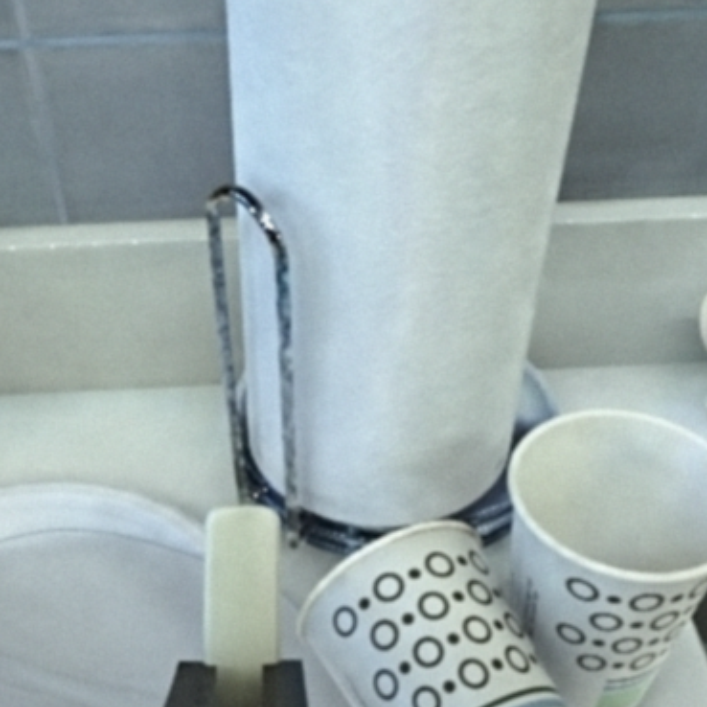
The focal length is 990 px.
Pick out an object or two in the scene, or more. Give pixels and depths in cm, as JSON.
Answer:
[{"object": "paper cup", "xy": [591, 512], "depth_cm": 44.2}, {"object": "paper towel holder", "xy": [263, 493], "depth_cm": 49.5}]

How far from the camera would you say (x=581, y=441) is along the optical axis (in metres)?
0.42

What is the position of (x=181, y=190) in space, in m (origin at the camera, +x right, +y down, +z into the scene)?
(-0.095, -0.088, 0.542)

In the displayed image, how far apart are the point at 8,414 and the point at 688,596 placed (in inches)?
15.52

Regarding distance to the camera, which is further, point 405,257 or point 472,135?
point 405,257

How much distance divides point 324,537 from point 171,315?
0.16m

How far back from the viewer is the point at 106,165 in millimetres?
529

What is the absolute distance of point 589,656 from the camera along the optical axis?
0.39 metres

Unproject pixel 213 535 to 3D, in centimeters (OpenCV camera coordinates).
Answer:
(-2.4, 3.1, 16.8)

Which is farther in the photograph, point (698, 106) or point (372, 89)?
point (698, 106)

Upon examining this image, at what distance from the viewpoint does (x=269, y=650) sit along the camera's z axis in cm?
16.9

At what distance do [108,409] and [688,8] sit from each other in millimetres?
376

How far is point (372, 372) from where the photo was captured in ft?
1.32

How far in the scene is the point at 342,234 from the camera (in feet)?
1.21

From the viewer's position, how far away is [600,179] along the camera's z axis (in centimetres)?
56.5

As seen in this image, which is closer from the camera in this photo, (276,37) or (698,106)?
(276,37)

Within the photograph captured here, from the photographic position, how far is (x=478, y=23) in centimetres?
32.0

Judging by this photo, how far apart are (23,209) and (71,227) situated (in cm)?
2.7
